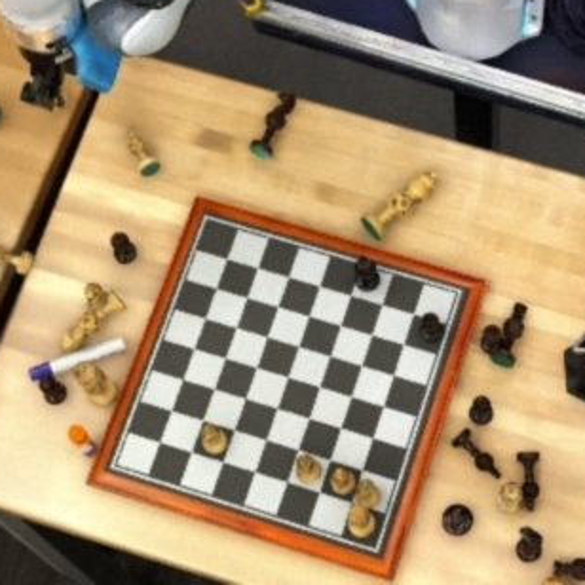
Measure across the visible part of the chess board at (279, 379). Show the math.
True size ≈ 37.4 cm
Opposite edges: (142, 335), (440, 431)
Size in pixels = sqrt((440 - 142)^2 + (431 - 335)^2) = 313 px
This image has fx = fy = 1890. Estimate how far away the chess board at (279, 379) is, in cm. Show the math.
Distance from the camera = focal length * true size / size in pixels = 1890 * 37.4 / 313 = 225.8 cm
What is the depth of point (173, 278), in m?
2.286
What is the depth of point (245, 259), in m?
2.288
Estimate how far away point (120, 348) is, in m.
2.263
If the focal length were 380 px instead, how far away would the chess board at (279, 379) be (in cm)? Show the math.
Distance from the camera = focal length * true size / size in pixels = 380 * 37.4 / 313 = 45.4 cm
